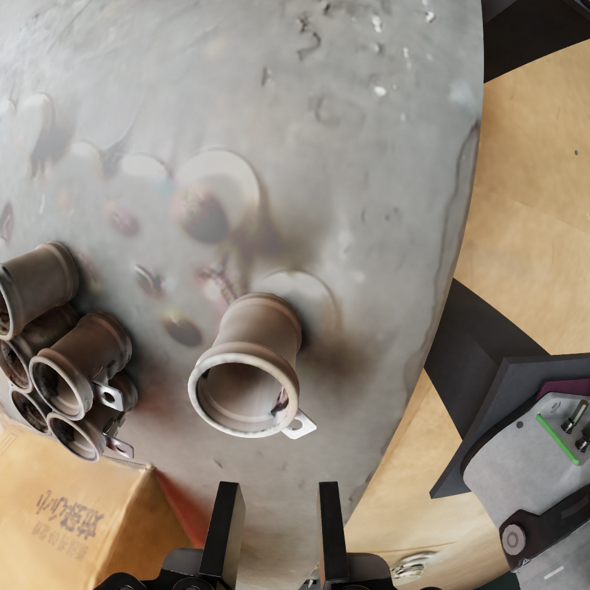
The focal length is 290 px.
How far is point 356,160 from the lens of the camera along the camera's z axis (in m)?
0.165

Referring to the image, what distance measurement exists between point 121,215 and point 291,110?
14.0 cm

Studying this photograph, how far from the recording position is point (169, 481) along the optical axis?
0.292 meters

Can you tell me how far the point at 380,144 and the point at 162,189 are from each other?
147 mm

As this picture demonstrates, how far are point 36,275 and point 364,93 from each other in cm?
25.9

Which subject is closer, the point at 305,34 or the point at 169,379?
the point at 305,34

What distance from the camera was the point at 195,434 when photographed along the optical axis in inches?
10.06

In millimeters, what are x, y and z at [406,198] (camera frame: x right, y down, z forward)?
(72, -63, 172)

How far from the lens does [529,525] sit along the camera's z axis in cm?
13.7

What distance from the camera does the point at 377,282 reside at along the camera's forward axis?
194 millimetres

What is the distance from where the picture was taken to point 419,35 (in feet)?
0.419

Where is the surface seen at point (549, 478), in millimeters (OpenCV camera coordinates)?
(234, 169, 154)

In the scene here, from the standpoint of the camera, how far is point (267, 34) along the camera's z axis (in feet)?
0.441

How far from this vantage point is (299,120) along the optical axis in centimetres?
15.7

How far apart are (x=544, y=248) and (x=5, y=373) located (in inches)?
69.09

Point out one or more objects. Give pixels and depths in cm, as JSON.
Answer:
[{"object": "head tube", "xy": [55, 278], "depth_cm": 17.2}]

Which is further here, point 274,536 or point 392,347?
point 274,536

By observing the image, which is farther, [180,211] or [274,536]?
[274,536]
